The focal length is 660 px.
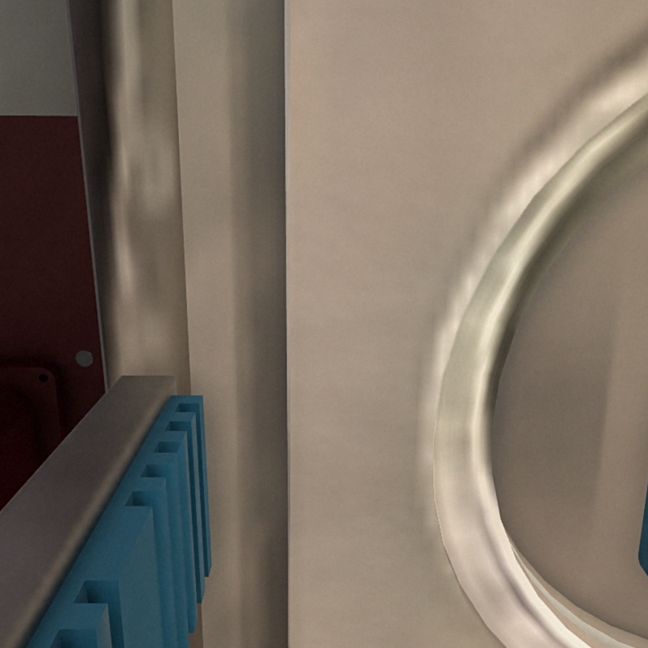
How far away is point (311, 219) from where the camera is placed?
0.218 ft

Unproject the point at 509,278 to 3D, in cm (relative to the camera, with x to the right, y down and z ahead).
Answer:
(2.0, -0.5, 7.1)

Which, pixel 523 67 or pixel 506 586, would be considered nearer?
pixel 523 67

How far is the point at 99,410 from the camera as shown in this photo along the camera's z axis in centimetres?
6.1

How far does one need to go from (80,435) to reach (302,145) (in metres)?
0.03

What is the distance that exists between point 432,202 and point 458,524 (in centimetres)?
3.9

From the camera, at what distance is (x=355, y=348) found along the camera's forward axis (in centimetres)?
7.1

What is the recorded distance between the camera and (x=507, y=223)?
67 millimetres

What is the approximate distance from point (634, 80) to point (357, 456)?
0.157 feet

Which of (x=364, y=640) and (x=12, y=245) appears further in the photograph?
(x=12, y=245)

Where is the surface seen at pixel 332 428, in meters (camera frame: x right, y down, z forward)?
(0.001, 0.011, 0.073)

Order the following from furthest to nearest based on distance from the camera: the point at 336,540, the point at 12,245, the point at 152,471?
the point at 12,245 → the point at 336,540 → the point at 152,471

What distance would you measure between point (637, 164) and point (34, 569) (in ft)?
0.21

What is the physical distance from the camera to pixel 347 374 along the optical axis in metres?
0.07

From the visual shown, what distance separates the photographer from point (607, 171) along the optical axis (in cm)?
6.8

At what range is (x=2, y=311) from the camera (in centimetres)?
46.7

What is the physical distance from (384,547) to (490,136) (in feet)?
0.15

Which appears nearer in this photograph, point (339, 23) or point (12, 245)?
point (339, 23)

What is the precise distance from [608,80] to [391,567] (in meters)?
0.06

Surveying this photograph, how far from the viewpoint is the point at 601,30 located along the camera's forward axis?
0.06 m

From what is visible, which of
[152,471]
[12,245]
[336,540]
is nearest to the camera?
[152,471]

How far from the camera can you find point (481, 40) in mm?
61

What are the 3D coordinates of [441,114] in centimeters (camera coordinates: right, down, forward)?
(1.1, -2.0, 6.3)
